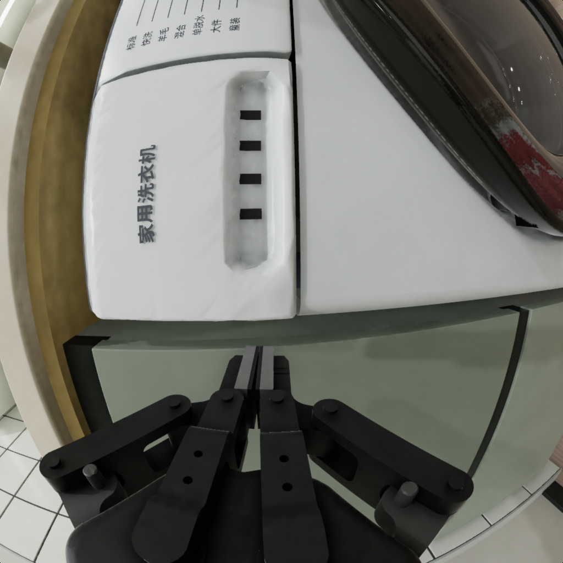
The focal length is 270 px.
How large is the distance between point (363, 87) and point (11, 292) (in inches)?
10.42

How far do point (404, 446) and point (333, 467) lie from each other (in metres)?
0.03

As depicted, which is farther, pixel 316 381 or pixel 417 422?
pixel 417 422

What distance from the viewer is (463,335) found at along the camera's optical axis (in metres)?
0.19

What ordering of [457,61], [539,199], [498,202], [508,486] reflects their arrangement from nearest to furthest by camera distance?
[457,61]
[539,199]
[498,202]
[508,486]

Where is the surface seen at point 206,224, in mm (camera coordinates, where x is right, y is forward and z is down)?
(-39, 138, -30)

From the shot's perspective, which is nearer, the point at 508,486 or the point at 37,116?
the point at 37,116

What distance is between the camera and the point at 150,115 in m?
0.12

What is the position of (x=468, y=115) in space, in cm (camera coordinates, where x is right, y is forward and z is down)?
(10.8, 11.1, -9.6)

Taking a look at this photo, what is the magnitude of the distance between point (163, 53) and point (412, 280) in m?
0.21

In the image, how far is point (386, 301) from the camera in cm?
16.1

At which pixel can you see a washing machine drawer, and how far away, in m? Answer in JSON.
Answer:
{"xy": [179, 257], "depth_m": 0.140}

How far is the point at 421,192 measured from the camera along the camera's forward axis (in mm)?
152

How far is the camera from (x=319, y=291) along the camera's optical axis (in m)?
0.15

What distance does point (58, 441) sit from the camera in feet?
0.46

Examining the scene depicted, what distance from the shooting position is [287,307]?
0.484 feet

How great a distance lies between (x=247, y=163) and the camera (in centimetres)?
14.4

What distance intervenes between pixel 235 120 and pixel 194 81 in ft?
0.12
